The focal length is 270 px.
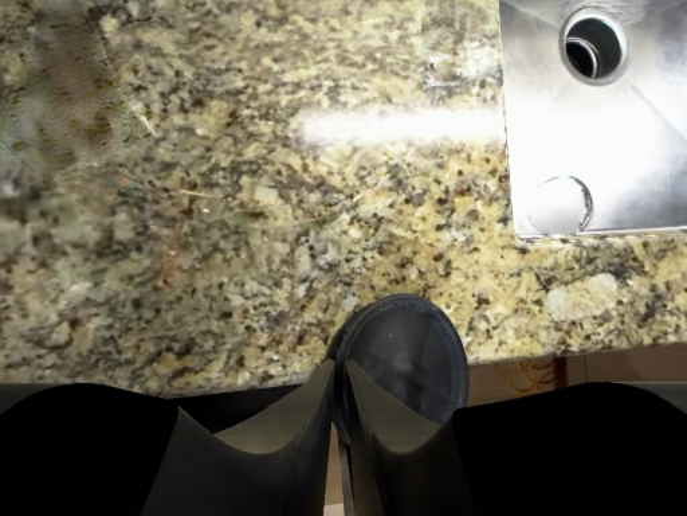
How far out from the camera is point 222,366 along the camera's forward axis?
0.630 ft

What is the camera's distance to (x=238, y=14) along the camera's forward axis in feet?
0.641

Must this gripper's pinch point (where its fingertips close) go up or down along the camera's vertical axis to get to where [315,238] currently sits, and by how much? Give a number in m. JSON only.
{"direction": "up", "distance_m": 0.062}

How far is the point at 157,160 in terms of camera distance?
19.0 centimetres

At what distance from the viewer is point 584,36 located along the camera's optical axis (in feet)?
1.387

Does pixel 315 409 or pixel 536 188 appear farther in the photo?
pixel 536 188

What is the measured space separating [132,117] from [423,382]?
0.254m

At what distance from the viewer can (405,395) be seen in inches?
5.32

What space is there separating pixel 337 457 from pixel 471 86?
1.167ft

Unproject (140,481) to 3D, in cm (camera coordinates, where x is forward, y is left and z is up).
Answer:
(3.4, 2.6, -2.8)

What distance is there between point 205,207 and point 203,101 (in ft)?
0.248

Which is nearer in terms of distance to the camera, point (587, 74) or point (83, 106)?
point (83, 106)

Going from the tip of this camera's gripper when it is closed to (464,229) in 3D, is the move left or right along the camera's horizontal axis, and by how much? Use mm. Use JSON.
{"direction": "right", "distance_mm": 95}

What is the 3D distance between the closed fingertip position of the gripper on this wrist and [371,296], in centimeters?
8.7

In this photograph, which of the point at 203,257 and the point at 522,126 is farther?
the point at 522,126

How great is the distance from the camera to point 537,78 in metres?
0.379

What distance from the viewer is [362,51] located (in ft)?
0.664

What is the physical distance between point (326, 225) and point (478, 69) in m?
0.169

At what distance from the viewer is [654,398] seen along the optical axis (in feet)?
0.046

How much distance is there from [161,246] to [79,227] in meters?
0.055

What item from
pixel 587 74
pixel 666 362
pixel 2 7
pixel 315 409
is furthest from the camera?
pixel 666 362

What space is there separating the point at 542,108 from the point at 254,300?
1.502 feet

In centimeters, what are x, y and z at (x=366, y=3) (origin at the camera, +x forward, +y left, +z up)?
(20.3, -1.8, 19.1)

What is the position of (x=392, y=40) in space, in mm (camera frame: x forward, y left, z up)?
(204, -37, 163)

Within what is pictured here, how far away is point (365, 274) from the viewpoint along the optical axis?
201 mm

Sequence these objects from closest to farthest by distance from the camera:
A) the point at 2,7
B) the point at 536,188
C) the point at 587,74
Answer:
the point at 2,7 < the point at 536,188 < the point at 587,74

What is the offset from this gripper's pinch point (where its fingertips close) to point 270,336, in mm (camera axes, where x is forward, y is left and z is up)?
(76, 51, -9)
